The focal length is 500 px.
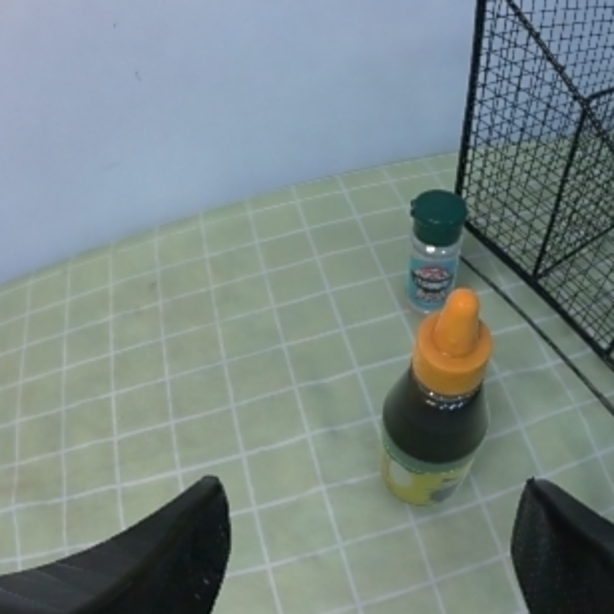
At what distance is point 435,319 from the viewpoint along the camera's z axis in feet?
0.625

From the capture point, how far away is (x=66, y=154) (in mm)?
396

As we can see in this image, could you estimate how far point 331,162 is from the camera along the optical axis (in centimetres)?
48.8

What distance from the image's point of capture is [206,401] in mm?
357

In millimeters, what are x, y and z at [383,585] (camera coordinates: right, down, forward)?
(45, 167, 264)

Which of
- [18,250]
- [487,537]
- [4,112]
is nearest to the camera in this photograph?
[487,537]

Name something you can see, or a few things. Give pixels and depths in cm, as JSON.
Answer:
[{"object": "dark seasoning bottle", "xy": [439, 461], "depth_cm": 22.0}, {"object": "black wire rack", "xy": [471, 230], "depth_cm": 37.0}, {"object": "small seasoning bottle", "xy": [425, 290], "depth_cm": 35.3}]

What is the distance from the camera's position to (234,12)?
0.346 meters

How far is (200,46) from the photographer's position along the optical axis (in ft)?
1.184

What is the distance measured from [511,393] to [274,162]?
303mm

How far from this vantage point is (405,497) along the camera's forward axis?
0.278 m

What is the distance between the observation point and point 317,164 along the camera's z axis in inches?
19.11

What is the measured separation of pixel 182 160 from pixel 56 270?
17.1 centimetres

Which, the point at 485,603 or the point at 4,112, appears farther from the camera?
the point at 4,112

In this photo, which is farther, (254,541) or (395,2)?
(395,2)

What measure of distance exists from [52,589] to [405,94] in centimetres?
47.5

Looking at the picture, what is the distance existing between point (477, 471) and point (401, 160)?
1.096 feet

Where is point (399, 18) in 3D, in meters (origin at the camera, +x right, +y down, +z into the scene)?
(0.075, -0.252, 0.379)
